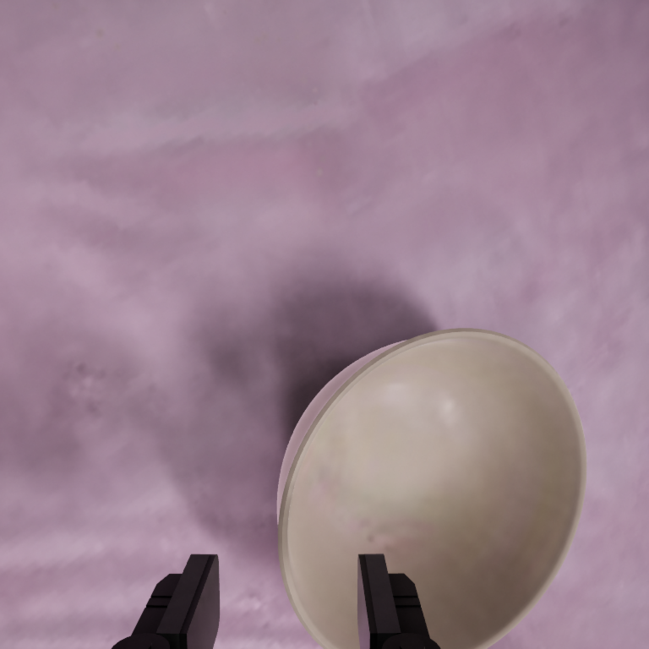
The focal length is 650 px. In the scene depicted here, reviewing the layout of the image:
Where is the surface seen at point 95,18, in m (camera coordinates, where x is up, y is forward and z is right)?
(0.094, 0.200, -0.070)

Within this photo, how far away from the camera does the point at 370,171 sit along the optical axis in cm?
24.4

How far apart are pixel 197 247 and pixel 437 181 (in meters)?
0.098

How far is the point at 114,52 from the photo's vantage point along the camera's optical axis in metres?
0.204

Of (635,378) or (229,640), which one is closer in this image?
(229,640)

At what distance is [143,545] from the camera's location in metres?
0.232

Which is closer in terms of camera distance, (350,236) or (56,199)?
(56,199)

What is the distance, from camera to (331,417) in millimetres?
242

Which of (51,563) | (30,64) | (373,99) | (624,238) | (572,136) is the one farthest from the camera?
(624,238)

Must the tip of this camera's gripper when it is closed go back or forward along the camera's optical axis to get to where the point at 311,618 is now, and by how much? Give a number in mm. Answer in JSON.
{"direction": "forward", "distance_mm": 30}

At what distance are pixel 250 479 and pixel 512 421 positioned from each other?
103 millimetres

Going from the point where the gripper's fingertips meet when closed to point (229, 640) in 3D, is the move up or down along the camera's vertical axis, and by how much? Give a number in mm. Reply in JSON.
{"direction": "down", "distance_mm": 50}

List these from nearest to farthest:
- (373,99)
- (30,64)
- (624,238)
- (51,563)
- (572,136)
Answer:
(30,64), (51,563), (373,99), (572,136), (624,238)

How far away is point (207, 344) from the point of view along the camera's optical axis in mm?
230

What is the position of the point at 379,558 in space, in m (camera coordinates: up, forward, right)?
(-0.061, 0.169, 0.014)

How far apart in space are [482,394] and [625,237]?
113 millimetres

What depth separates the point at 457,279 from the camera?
267mm

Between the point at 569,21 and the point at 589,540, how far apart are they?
0.783 feet

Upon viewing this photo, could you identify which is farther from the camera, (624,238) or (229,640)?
(624,238)

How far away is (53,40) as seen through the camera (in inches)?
7.74

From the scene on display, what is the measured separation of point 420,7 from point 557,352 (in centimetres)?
15.7

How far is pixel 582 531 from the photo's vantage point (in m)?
0.319

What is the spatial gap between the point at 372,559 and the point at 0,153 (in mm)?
159

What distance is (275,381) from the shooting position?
0.242 m

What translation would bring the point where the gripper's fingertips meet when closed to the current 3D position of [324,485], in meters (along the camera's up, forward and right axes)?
(0.010, 0.077, 0.010)

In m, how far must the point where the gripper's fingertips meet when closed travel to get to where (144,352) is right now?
0.095

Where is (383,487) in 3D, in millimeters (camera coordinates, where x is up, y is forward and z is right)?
(-65, 261, 23)
